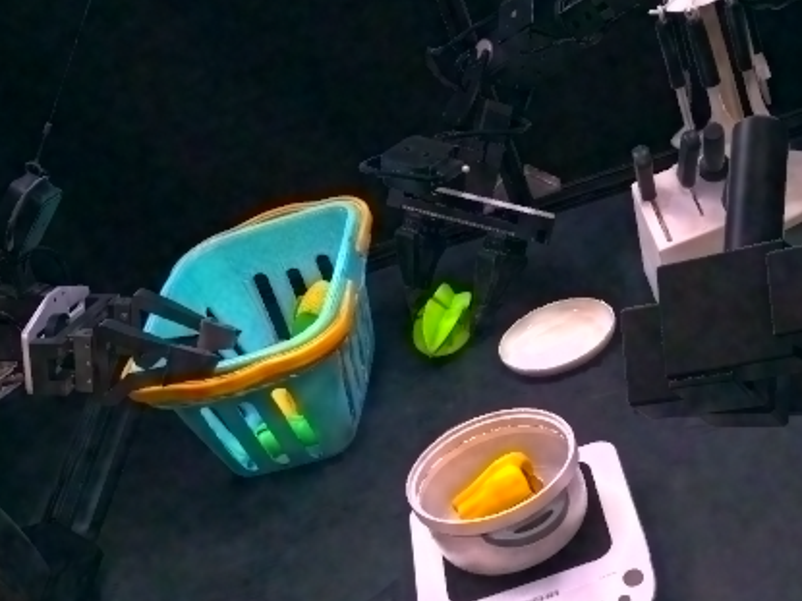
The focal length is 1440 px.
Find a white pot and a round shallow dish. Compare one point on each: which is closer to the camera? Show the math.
White pot: at (468, 449), depth ≈ 98.8 cm
Round shallow dish: at (544, 337), depth ≈ 121.1 cm
Compare the depths: 98.8 < 121.1
Closer to the camera: white pot
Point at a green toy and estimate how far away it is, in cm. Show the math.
Location: (445, 341)
Edges: (413, 328), (463, 328)
Size in pixels = 463 - 413 = 50 px
Actual size ≈ 4.3 cm
Depth = focal length * actual size / size in pixels = 1440 * 4.3 / 50 = 123.8 cm
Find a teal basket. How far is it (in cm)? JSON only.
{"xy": [290, 240], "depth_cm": 128.0}
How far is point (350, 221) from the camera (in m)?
1.211
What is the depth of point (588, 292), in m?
1.248
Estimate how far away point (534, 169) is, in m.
1.379
